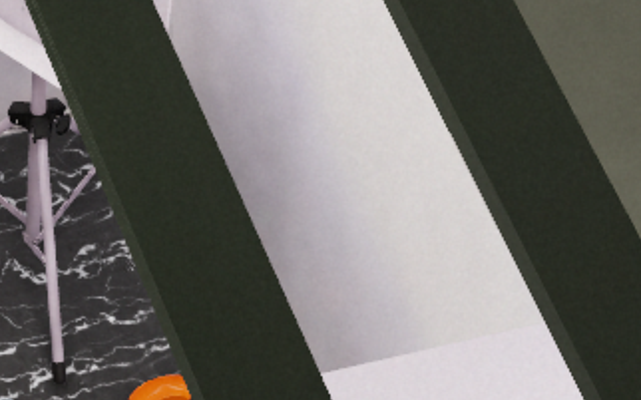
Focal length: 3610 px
Along the viewing direction, how far away is the spot at pixel x=130, y=337?
Answer:
~4.49 m
Range to the spot at pixel x=40, y=363?
Answer:
~4.45 m
how far away is the spot at pixel x=8, y=168 from the camera in this shot
Answer:
~4.66 m
how far away is the spot at pixel x=114, y=269 from the spot at pixel x=108, y=369
Answer:
~0.16 m
How much distance separates the camera from the spot at pixel x=54, y=277?
Answer:
~4.40 m
